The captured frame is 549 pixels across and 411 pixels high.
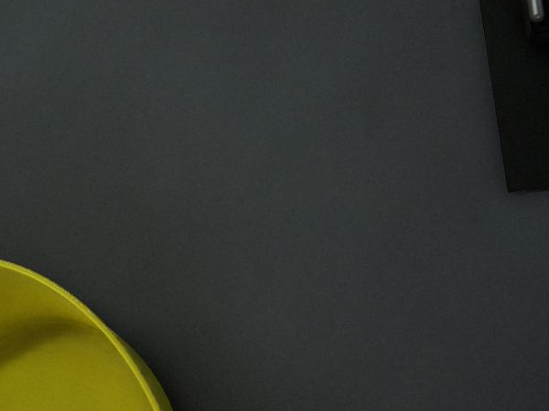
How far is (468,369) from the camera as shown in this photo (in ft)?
0.776

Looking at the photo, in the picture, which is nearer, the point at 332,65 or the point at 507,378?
the point at 507,378

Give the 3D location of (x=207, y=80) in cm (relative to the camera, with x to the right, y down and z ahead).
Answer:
(-2.8, -5.2, 26.9)

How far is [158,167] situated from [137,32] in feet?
0.200

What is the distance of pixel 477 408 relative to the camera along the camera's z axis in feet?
0.772

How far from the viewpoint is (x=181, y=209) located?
0.269 m

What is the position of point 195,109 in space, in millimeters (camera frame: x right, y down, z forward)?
(-33, -40, 270)

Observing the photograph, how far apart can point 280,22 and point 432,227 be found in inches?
3.93

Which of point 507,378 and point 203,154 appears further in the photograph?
point 203,154

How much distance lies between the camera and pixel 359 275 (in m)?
0.248

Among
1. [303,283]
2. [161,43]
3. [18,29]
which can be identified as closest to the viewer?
[303,283]

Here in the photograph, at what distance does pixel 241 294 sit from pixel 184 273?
1.02 inches

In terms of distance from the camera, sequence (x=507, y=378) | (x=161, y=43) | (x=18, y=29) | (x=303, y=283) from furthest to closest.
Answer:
(x=18, y=29)
(x=161, y=43)
(x=303, y=283)
(x=507, y=378)

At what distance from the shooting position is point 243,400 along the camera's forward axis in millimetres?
257

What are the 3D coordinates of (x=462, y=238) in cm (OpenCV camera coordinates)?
(6.6, 1.2, 24.0)

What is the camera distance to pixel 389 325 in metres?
0.244

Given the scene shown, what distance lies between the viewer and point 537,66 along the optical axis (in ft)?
0.769

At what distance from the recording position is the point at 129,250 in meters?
0.274

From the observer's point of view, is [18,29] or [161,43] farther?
[18,29]

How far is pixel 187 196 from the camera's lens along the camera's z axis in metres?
0.269

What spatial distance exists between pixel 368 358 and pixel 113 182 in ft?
0.422

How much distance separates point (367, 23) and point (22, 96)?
160 millimetres

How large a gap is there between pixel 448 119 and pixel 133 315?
0.487 feet
